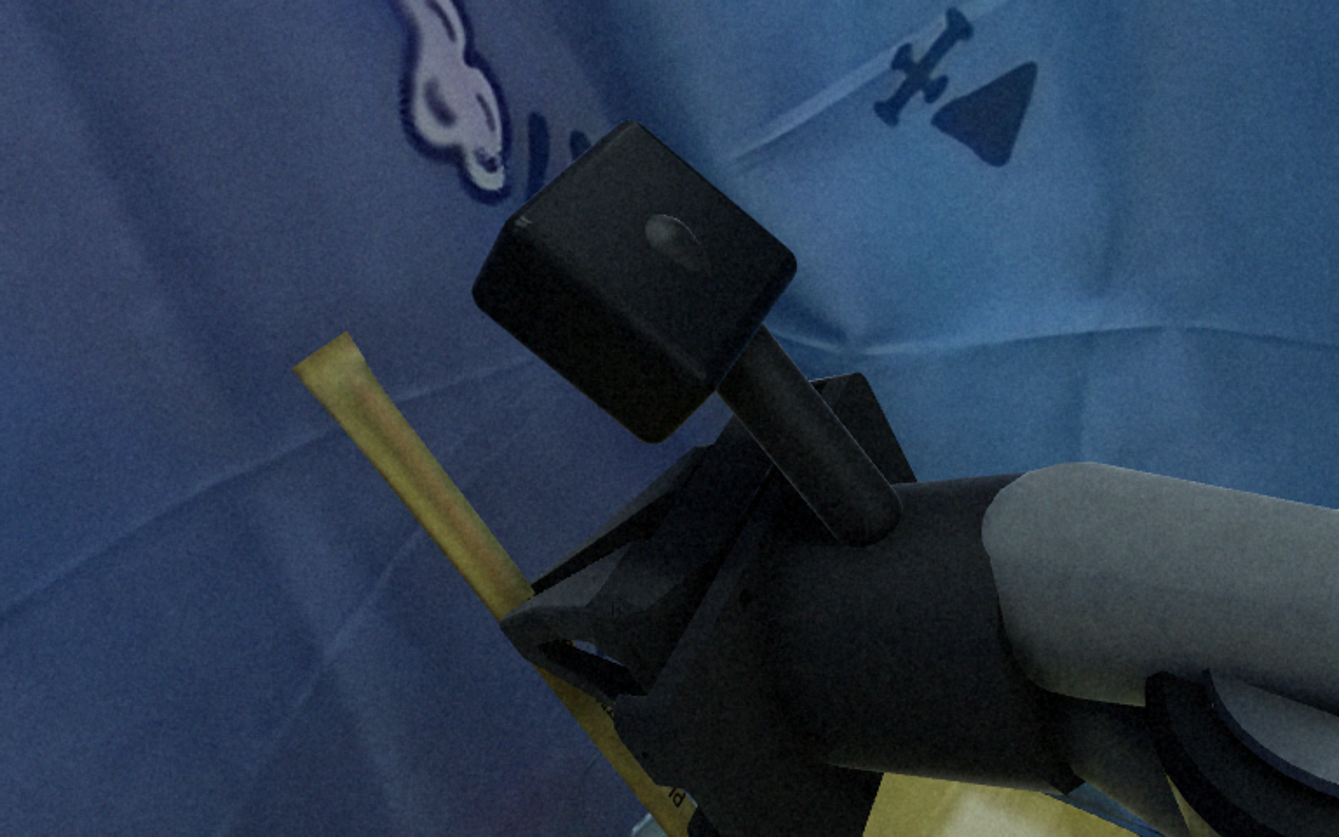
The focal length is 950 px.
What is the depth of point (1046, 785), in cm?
16.1
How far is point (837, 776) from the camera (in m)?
0.192
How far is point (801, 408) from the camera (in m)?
0.164
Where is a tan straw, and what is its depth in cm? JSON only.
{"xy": [435, 511], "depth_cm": 24.3}
